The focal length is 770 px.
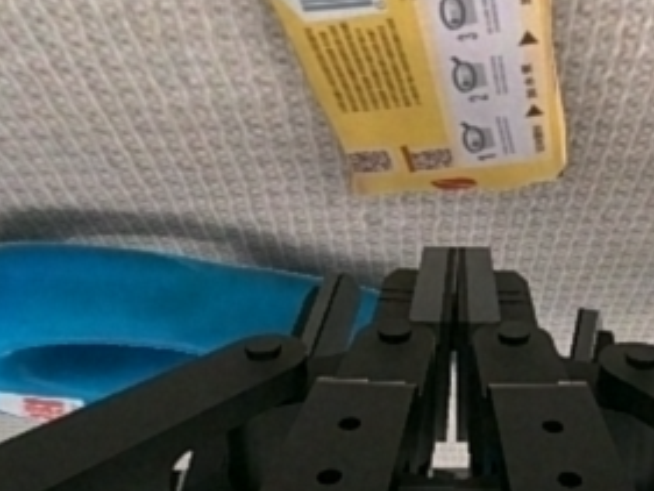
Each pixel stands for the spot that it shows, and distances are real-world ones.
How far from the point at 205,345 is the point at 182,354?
0.04 m

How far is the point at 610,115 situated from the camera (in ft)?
0.83

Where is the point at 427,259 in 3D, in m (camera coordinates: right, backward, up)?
(0.019, -0.146, -0.003)

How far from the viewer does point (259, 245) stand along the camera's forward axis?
36.5cm

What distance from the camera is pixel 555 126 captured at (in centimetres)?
23.5

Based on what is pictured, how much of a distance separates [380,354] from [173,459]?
1.16 inches

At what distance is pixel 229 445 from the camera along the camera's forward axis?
0.377 ft

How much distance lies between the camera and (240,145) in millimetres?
296

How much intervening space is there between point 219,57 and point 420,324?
0.525 ft

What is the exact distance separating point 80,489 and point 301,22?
145mm

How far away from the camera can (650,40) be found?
221 mm

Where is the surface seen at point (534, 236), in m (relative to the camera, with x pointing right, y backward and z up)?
(0.093, -0.334, 0.004)

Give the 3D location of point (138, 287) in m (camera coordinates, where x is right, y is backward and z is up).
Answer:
(-0.074, -0.336, -0.016)

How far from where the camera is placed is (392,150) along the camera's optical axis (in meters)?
0.25

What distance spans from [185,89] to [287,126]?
0.121ft

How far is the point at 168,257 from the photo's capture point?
0.35 m

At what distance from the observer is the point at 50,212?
356mm
